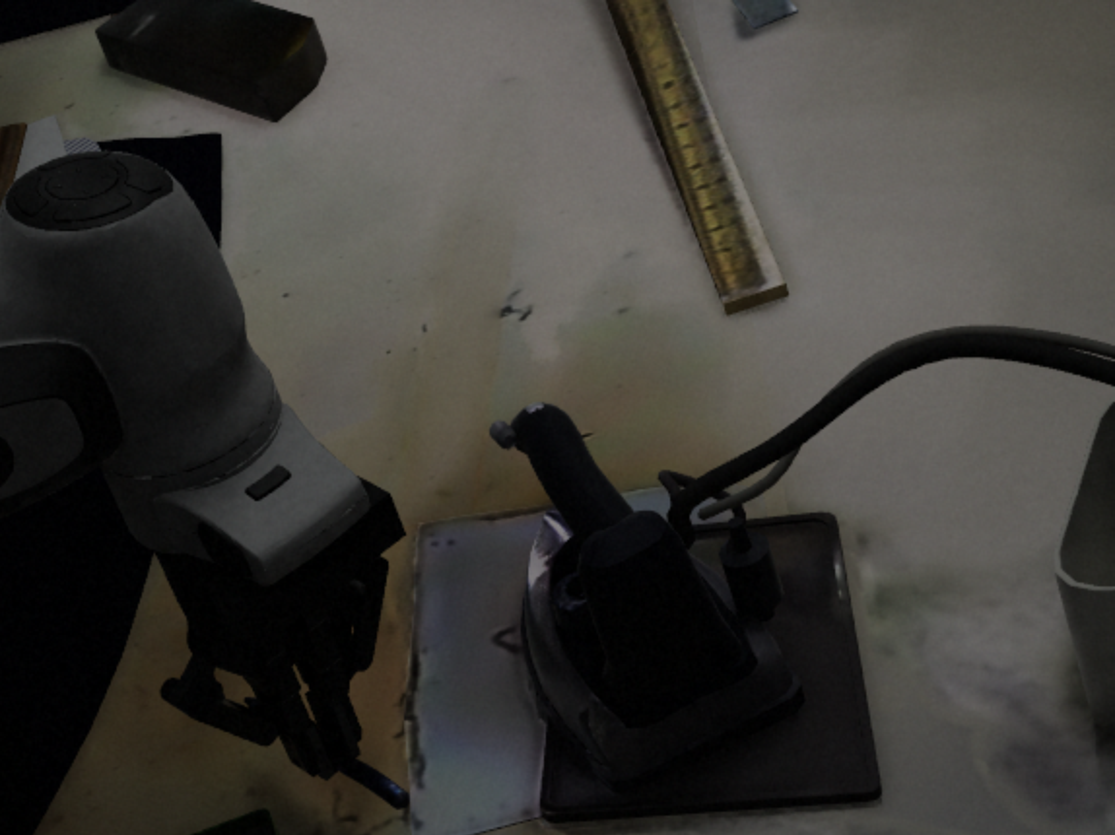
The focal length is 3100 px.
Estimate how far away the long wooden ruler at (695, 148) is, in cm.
195.0
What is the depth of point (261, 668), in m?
1.48
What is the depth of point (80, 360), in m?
1.33
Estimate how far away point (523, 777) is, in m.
1.56
